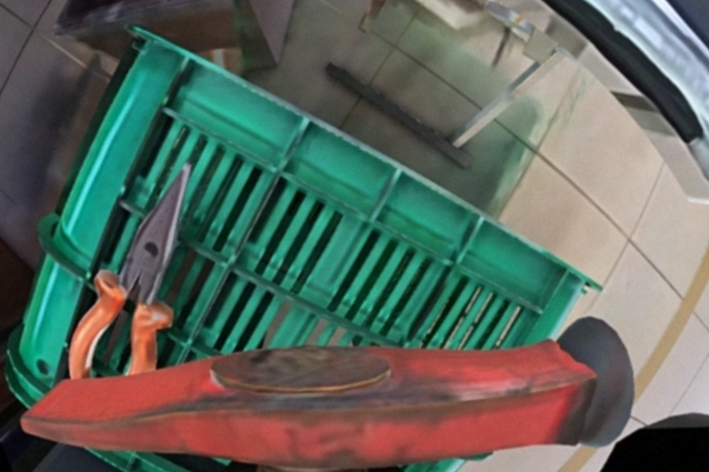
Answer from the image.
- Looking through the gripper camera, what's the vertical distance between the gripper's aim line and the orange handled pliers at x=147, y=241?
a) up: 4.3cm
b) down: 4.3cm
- a) up: 4.3cm
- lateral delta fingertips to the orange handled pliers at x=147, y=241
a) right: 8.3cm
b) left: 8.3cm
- b) left: 8.3cm
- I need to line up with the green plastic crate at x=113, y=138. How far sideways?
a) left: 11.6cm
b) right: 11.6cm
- a) left: 11.6cm
